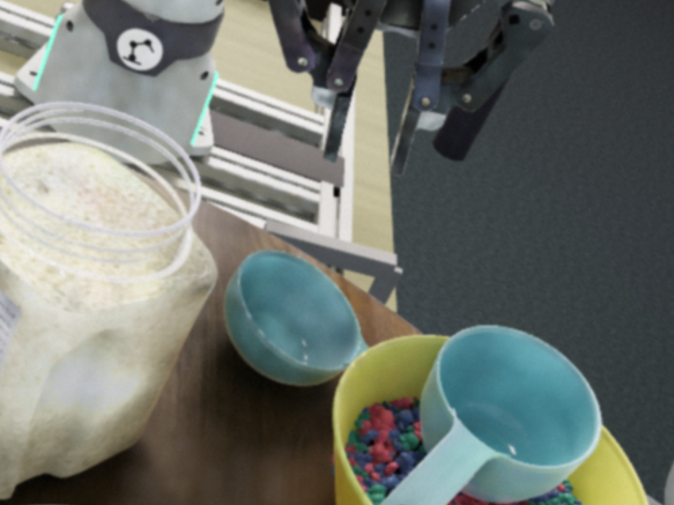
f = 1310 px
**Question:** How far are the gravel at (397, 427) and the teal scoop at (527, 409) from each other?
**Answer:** 7.3cm

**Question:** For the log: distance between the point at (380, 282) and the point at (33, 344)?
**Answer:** 66.7cm

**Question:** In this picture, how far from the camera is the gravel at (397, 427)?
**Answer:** 68.3cm

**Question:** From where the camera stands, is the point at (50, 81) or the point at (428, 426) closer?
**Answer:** the point at (428, 426)

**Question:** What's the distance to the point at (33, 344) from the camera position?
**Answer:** 52.9cm

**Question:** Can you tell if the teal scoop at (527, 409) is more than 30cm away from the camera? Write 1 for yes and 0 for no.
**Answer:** 1

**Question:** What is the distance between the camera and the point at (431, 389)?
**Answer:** 64.4cm

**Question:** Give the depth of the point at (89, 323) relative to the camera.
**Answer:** 52.8cm

